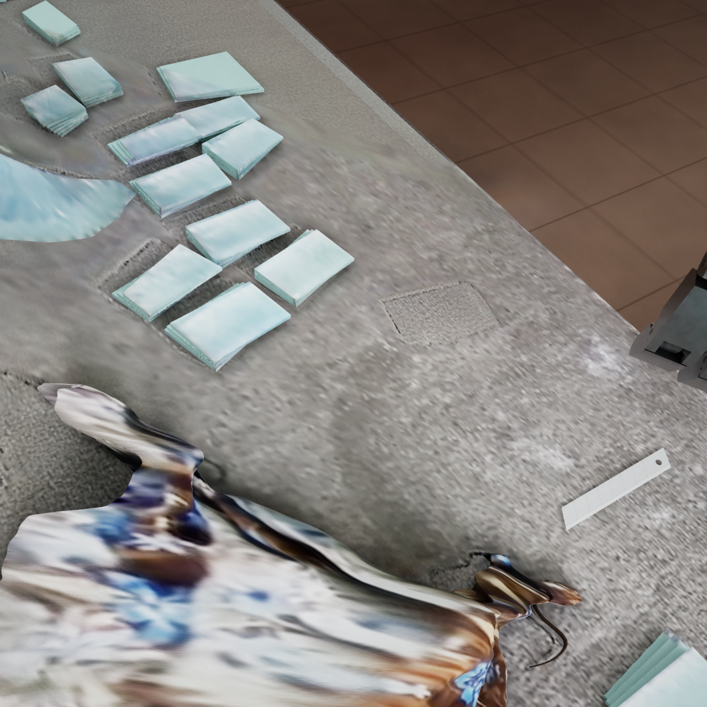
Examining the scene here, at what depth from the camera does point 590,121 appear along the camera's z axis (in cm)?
224.9

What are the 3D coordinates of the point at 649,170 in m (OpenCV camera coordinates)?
(0.839, -0.518, 2.117)

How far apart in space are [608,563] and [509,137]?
1.85 m

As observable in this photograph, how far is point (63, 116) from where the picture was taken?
0.70 meters

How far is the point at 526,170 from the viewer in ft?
6.75

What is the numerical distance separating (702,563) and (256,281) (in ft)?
1.27

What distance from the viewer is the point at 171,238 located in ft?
2.08

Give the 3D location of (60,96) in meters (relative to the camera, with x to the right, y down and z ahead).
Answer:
(-0.280, -0.245, 0.712)

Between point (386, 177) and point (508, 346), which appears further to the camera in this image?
point (386, 177)

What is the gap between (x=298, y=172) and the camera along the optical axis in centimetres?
70.9

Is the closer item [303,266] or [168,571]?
[168,571]

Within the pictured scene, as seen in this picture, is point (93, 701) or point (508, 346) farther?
point (508, 346)

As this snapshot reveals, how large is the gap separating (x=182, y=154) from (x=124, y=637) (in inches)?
17.96

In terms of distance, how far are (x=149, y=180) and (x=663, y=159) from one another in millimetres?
1890

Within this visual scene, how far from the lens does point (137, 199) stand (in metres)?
0.66

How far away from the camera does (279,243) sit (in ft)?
2.11

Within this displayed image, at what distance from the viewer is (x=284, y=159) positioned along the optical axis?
2.357 feet
